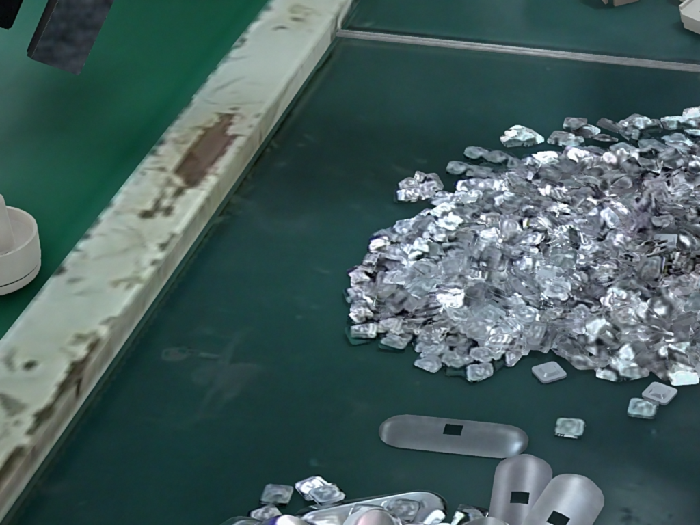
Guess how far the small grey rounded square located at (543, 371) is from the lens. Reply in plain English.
The small grey rounded square located at (543, 371) sits about 70.2 cm away.
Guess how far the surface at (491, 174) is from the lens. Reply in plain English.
The surface at (491, 174) sits about 83.1 cm away.
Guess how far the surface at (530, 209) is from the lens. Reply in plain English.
The surface at (530, 209) sits about 77.4 cm away.
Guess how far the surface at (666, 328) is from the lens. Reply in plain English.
The surface at (666, 328) sits about 71.6 cm away.
